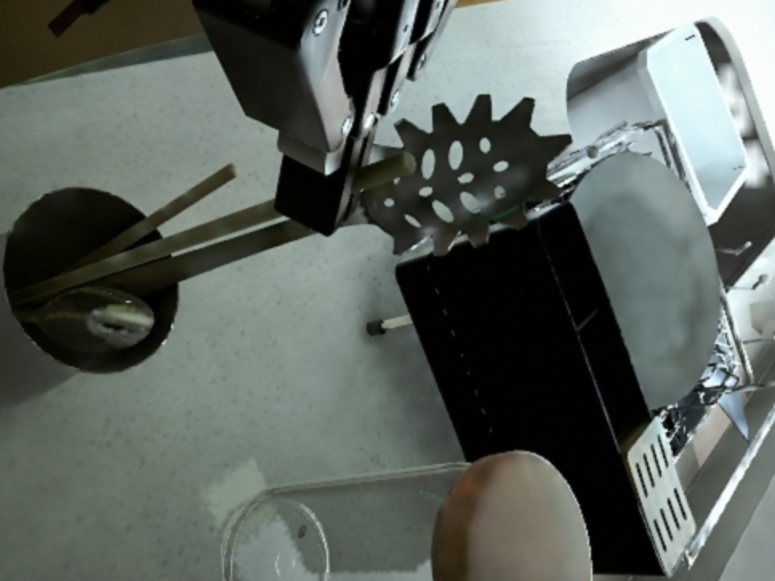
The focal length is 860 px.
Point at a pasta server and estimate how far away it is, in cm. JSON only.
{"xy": [522, 168], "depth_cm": 37.5}
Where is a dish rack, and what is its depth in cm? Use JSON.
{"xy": [724, 388], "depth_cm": 85.1}
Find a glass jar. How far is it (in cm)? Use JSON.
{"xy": [324, 562], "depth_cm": 49.2}
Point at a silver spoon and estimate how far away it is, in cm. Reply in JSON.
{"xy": [72, 325], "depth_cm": 38.1}
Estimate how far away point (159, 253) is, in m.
0.32
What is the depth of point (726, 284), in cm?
134.5
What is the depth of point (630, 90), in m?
1.30
